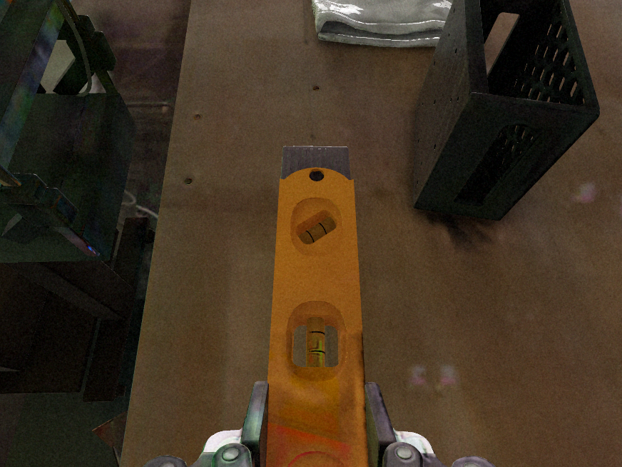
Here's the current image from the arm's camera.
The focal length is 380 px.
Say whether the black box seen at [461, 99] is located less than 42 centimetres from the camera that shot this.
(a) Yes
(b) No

a

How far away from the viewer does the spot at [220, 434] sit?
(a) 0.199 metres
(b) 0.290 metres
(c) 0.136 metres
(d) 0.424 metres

c

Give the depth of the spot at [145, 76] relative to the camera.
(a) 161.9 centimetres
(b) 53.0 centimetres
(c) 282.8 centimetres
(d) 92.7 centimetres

a

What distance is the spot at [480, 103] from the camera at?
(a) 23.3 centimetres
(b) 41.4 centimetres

a

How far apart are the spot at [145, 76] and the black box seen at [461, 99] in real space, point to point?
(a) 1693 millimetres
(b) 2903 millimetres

a

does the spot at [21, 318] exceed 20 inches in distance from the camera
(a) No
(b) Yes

b

